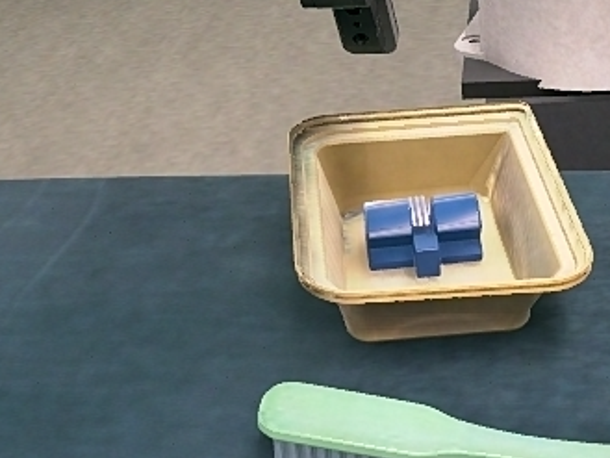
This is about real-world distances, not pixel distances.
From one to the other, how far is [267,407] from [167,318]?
0.132 meters

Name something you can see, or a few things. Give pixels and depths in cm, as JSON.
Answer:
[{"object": "beige food container", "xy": [377, 303], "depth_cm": 58.4}, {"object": "mint green brush", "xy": [292, 412], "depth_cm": 52.6}]

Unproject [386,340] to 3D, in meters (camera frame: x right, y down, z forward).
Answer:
(0.037, 0.051, 0.607)

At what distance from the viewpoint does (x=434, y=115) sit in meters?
0.716

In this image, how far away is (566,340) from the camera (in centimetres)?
59.8

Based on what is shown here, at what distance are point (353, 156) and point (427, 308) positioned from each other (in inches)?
5.73

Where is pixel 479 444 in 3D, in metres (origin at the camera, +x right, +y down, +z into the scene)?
(0.067, 0.082, 0.514)

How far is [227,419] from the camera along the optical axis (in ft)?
1.865

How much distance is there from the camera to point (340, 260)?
662 mm

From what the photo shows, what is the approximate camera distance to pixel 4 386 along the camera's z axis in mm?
607

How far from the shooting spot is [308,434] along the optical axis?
1.687 ft

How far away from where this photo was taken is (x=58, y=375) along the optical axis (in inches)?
24.06

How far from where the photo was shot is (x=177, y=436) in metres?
0.561

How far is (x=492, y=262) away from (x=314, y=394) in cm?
16.2

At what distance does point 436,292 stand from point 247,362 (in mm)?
99
